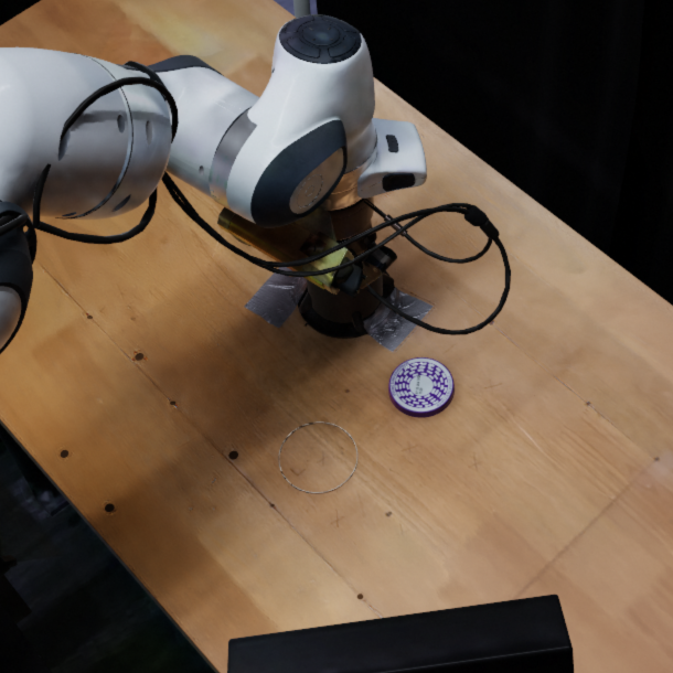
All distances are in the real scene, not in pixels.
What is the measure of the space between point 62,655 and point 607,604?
1.169m

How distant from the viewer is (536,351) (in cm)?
135.8

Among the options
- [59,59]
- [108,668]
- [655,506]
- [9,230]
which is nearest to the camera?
[9,230]

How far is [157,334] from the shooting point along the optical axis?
140.1cm

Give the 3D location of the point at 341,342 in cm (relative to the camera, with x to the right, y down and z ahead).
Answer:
(0.5, 0.6, 138.0)

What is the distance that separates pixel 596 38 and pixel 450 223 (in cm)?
32.2

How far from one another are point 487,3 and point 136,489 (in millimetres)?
861

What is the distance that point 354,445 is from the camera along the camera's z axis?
1312 millimetres

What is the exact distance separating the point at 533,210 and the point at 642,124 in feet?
1.527

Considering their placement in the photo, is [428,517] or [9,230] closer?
[9,230]

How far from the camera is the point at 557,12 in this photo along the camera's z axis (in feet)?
5.316

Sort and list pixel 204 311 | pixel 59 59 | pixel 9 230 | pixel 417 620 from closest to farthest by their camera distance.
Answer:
pixel 417 620
pixel 9 230
pixel 59 59
pixel 204 311

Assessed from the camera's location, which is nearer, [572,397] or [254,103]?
[254,103]

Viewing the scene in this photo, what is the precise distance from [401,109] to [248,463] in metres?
0.486

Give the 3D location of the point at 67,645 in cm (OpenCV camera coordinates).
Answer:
(-43.4, 50.0, 212.3)

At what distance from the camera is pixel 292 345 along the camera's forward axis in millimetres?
1382

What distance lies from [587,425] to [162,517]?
0.428 metres

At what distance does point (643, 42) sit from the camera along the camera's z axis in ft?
5.687

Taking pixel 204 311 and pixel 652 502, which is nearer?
pixel 652 502

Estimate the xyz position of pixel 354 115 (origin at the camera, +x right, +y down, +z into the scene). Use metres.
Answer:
(0.015, -0.187, 1.117)

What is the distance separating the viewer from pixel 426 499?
1278 mm

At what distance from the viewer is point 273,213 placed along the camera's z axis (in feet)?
3.558

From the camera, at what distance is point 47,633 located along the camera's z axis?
213.7 cm
